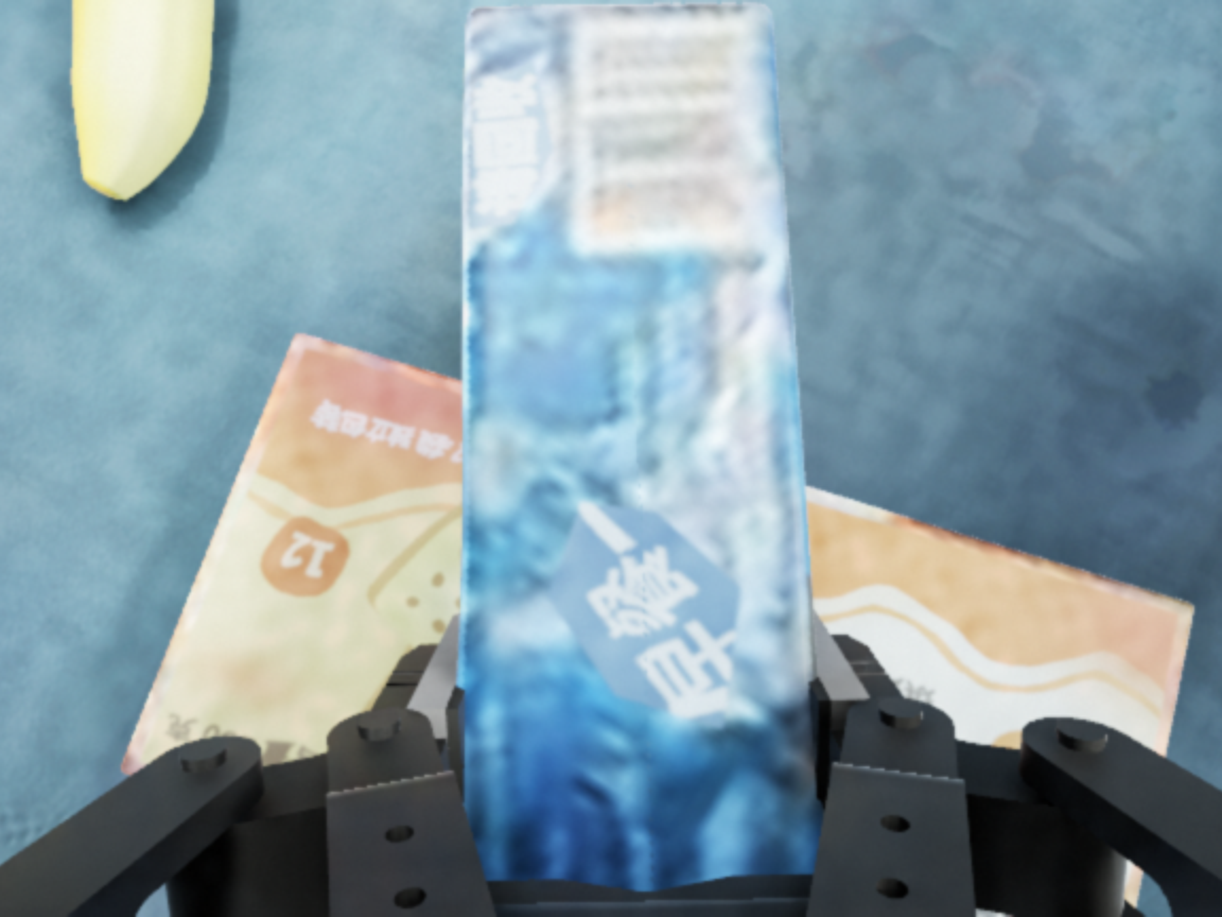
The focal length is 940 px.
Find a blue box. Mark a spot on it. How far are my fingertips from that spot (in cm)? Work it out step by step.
Where the fingertips would meet: at (633, 677), depth ≈ 15.1 cm
Blue box: at (622, 669), depth ≈ 12.3 cm
Ahead = object depth - fingertip depth = 12.3 - 15.1 = -2.8 cm
Right of the fingertips ≈ -0.2 cm
Down from the fingertips ≈ -0.8 cm
Straight-line distance = √(ahead² + right² + down²) = √((-2.8)² + (-0.2)² + (-0.8)²) = 2.9 cm
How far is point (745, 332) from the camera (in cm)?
13.2
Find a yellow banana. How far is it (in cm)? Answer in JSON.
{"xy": [130, 92], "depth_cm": 23.5}
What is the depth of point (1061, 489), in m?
0.243
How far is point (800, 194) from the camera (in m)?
0.257
